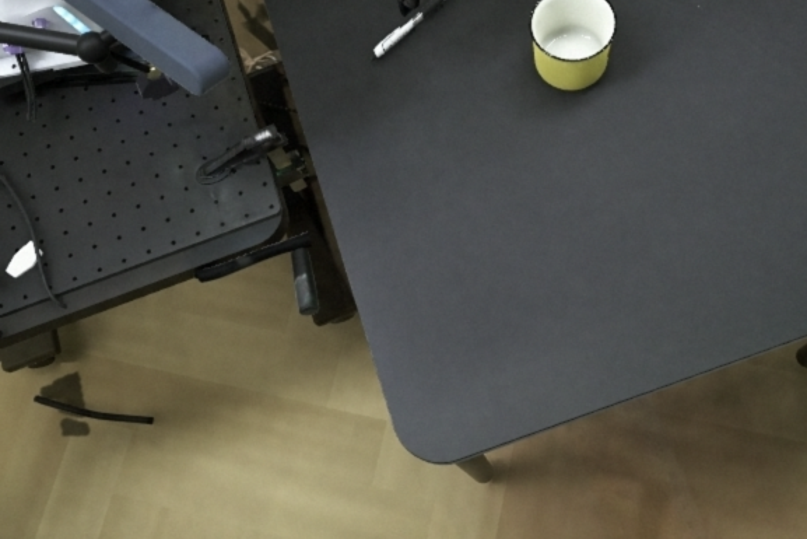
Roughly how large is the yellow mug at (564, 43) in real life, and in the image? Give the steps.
True span ≈ 11.1 cm
Edge pixels: (538, 69), (608, 0)
Span in the image = √((608 - 538)² + (69 - 0)²) = 98 px
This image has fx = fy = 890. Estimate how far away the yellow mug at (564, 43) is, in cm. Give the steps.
Distance = focal length · true span / span in the image = 890 · 11.1 / 98 = 100.8 cm
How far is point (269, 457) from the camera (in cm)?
167.9
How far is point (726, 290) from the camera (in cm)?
96.0
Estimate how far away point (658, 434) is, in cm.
162.2
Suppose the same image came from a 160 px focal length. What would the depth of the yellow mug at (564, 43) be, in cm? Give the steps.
Distance = focal length · true span / span in the image = 160 · 11.1 / 98 = 18.1 cm
